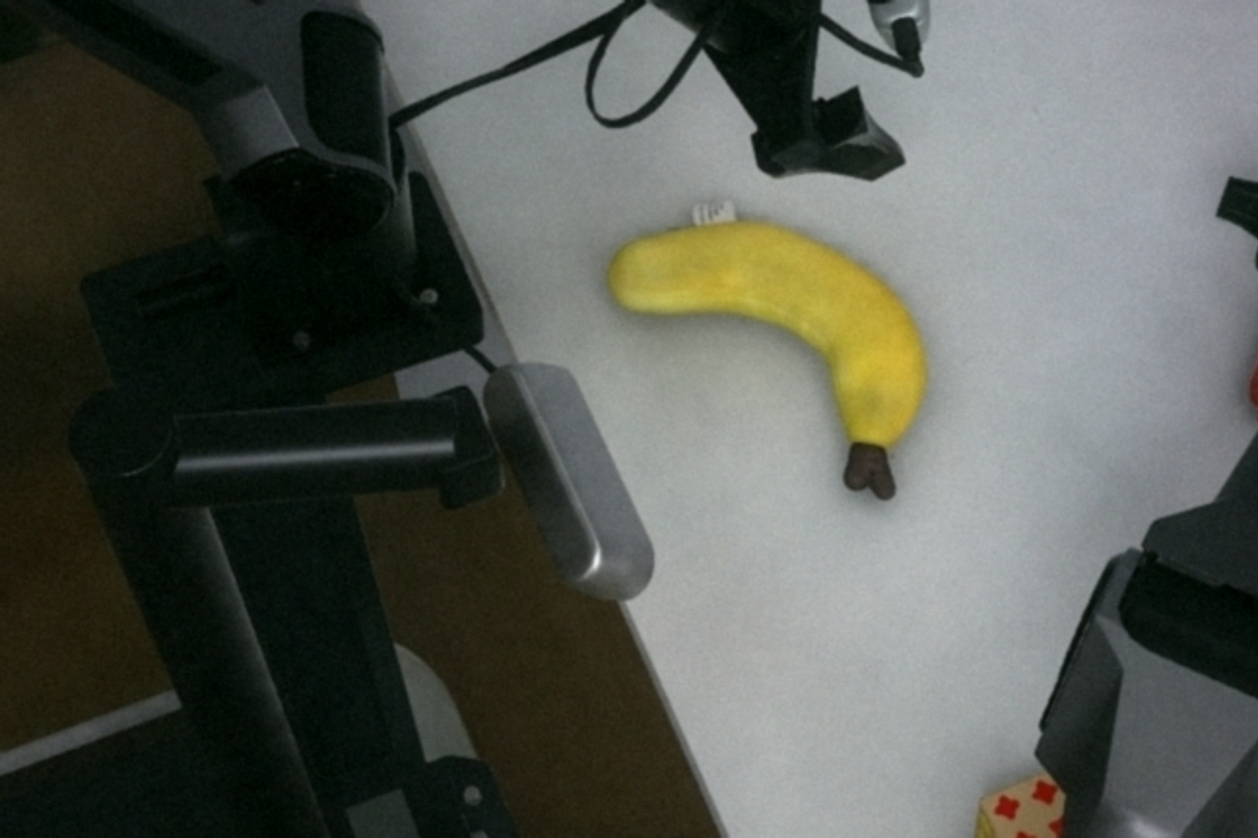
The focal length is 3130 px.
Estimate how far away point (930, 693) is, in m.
1.473
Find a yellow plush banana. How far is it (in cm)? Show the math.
Position in the image: (864, 340)
Edges: (674, 230), (910, 421)
Size in the image = √((910 − 674)² + (421 − 230)²) = 304 px
True size ≈ 15.4 cm
Distance from the camera = focal length × true size ÷ size in the image = 3130 × 15.4 ÷ 304 = 158.6 cm
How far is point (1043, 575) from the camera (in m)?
1.501
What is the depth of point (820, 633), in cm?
148.8
